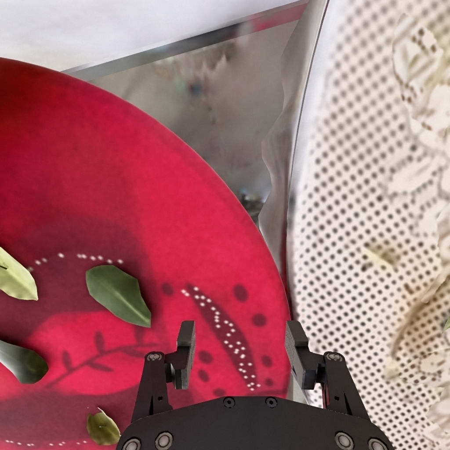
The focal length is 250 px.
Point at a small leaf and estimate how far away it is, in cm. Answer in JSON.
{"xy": [104, 436], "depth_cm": 24.3}
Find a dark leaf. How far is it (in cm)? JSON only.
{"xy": [26, 371], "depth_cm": 22.4}
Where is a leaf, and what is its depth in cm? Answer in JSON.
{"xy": [124, 289], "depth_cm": 20.4}
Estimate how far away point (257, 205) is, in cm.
101.7
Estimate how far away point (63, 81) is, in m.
0.171
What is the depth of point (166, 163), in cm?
18.3
